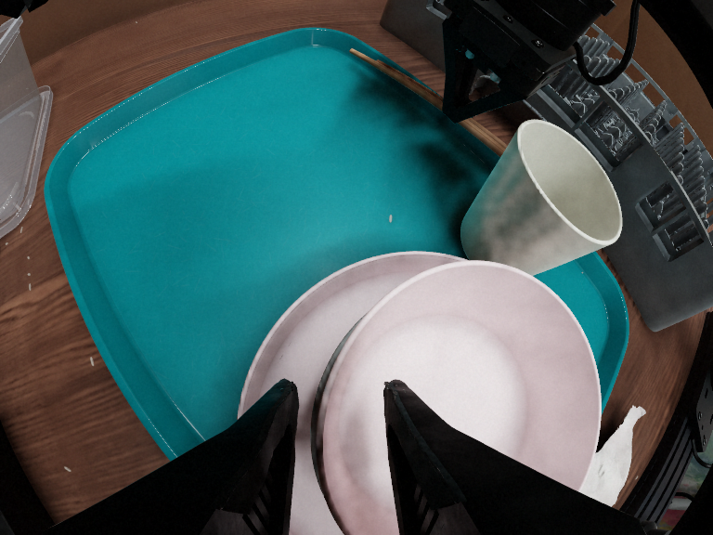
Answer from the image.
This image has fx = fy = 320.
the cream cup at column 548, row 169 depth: 16.8 centimeters
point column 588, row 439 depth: 9.7 centimeters
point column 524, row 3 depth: 10.6 centimeters
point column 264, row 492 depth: 6.1 centimeters
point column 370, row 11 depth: 33.3 centimeters
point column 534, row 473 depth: 3.8 centimeters
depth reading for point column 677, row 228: 23.0 centimeters
